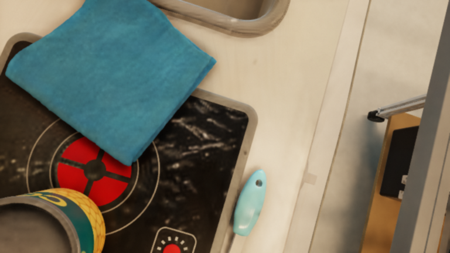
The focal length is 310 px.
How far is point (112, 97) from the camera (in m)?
0.221
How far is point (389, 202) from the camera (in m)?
0.712
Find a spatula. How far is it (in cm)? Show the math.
Location: (244, 204)
Opposite edges: (235, 207), (259, 215)
Size in the image = √((259 − 235)² + (215 − 207)²) = 25 px
Actual size ≈ 1.9 cm
Depth = focal length × actual size / size in the image = 310 × 1.9 / 25 = 23.6 cm
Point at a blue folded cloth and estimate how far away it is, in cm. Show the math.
Location: (101, 64)
Opposite edges: (64, 121), (157, 8)
Size in the image = √((157 − 64)² + (121 − 8)²) = 146 px
Actual size ≈ 10.7 cm
Depth = focal length × actual size / size in the image = 310 × 10.7 / 146 = 22.7 cm
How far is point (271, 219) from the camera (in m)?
0.236
